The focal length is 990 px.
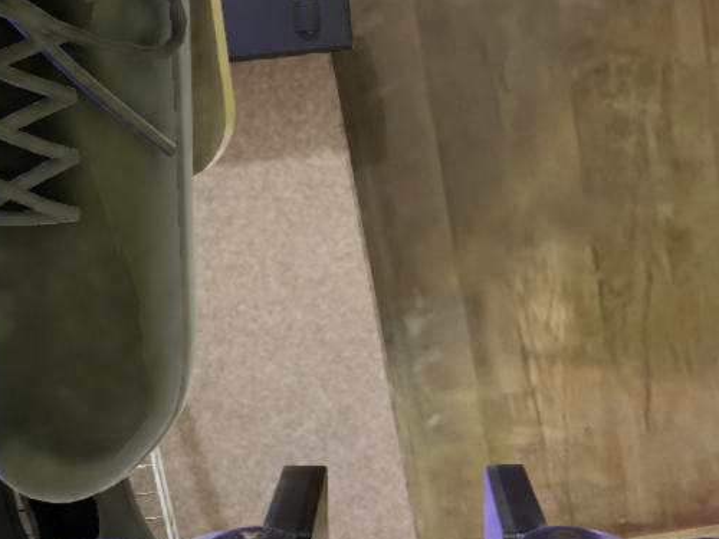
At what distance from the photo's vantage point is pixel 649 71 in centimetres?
105.1

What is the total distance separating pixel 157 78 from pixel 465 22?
2.584ft

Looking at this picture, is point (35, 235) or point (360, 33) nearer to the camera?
point (35, 235)

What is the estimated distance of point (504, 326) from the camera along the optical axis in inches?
44.00

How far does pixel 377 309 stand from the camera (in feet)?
3.669

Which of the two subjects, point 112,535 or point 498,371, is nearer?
point 112,535

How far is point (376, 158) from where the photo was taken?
3.551 ft

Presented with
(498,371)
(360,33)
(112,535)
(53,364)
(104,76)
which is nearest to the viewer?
(104,76)

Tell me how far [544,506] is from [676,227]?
0.363 metres

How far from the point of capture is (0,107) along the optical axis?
0.270m

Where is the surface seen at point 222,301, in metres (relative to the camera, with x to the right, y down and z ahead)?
(-0.154, 0.036, 1.115)

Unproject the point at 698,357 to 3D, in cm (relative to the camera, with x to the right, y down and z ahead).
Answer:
(38.9, 10.1, 111.7)

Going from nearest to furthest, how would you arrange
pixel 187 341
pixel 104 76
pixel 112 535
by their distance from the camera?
pixel 104 76, pixel 187 341, pixel 112 535

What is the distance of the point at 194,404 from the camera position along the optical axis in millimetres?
1143

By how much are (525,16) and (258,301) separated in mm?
427

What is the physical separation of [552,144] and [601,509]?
439 millimetres

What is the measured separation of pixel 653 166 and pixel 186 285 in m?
0.829

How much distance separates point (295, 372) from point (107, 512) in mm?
278

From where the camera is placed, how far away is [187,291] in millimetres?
348

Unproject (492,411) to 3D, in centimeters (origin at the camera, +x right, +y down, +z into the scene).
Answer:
(15.5, 16.5, 114.0)

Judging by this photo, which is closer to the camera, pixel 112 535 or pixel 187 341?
pixel 187 341

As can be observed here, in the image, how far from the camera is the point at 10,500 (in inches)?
39.28

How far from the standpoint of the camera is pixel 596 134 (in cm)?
106.7
